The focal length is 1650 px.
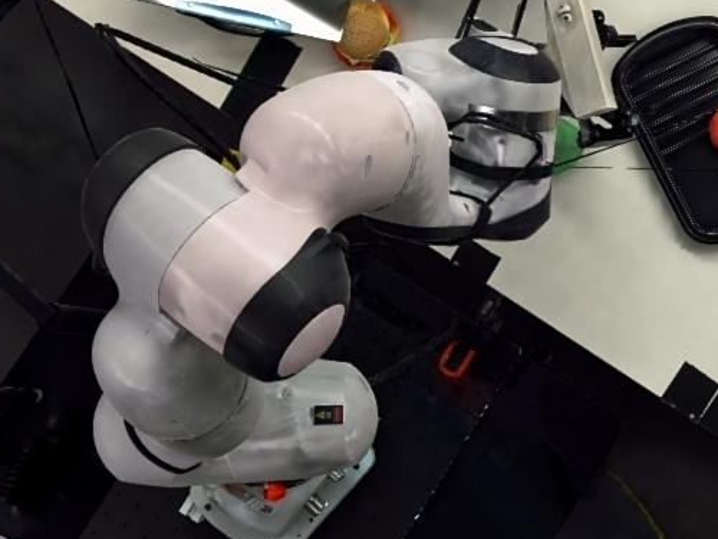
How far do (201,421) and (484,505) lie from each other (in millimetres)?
649

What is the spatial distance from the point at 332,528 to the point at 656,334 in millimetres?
432

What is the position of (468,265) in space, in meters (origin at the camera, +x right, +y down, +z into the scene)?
(0.126, -0.005, 1.905)

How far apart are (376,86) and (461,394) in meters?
0.678

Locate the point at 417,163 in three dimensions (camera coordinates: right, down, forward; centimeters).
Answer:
(4.5, -8.2, 128.5)

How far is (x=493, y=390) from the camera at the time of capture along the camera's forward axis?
73.80 inches

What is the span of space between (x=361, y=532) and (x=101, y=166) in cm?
77.5

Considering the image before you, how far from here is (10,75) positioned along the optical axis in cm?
281.7

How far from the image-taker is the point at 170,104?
152.5 cm

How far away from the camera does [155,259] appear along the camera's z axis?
1205 millimetres

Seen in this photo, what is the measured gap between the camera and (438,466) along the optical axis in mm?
1877

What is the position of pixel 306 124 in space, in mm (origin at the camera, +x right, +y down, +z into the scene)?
(-37, -104, 1208)

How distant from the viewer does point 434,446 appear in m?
1.879

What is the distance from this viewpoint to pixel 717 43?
1.875 metres

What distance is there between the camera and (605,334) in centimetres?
187.5

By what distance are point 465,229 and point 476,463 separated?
1.695 ft

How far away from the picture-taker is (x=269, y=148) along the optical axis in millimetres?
1216
